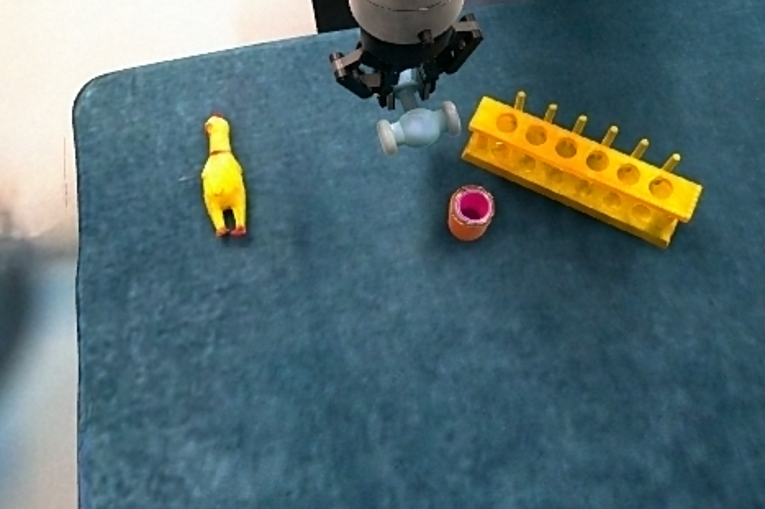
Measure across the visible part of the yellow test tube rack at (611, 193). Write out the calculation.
Physical span: about 22.6 cm
Edge pixels: (475, 114), (692, 210)
Span in pixels = sqrt((692 - 475)^2 + (210 - 114)^2) = 237 px
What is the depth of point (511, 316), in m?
0.834
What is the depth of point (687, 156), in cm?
88.4
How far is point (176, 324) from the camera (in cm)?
86.4
